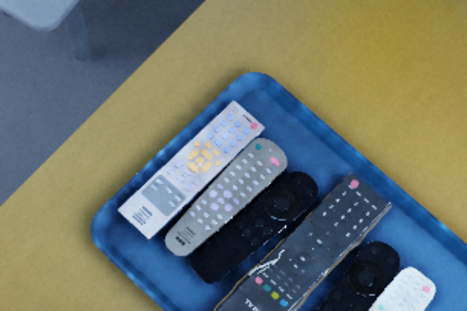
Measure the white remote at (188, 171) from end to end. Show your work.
True span ≈ 17.0 cm
Edge pixels: (133, 225), (249, 113)
Apparent span = √((249 - 133)² + (225 - 113)²) = 161 px
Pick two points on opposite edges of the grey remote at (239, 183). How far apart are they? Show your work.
True span ≈ 15.8 cm
Edge pixels: (171, 252), (278, 145)
Apparent span = √((278 - 171)² + (252 - 145)²) = 151 px
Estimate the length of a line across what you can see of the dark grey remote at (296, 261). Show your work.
True span ≈ 5.6 cm
Edge pixels: (278, 244), (320, 283)
Apparent span = √((320 - 278)² + (283 - 244)²) = 57 px
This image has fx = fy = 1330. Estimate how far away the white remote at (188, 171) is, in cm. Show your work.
Distance from the camera = focal length × true span / apparent span = 1330 × 17.0 / 161 = 140.4 cm
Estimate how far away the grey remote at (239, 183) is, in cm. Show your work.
Distance from the camera = focal length × true span / apparent span = 1330 × 15.8 / 151 = 139.2 cm
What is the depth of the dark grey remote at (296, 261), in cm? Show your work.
Distance from the camera = focal length × true span / apparent span = 1330 × 5.6 / 57 = 130.7 cm
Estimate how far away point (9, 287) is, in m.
1.336
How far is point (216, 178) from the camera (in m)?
1.392
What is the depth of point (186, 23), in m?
1.472
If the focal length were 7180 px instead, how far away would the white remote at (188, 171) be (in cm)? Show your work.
Distance from the camera = focal length × true span / apparent span = 7180 × 17.0 / 161 = 758.1 cm
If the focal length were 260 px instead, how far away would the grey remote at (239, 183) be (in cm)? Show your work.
Distance from the camera = focal length × true span / apparent span = 260 × 15.8 / 151 = 27.2 cm
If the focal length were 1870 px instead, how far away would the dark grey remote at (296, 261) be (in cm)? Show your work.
Distance from the camera = focal length × true span / apparent span = 1870 × 5.6 / 57 = 183.7 cm
